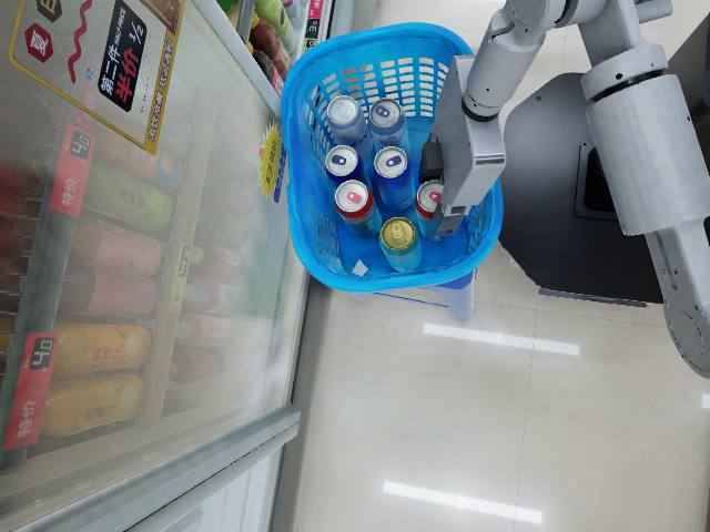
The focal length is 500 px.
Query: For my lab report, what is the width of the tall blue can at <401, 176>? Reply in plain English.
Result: Approximately 2.5 in.
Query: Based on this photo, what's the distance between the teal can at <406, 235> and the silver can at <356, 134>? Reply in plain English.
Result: 8.9 in
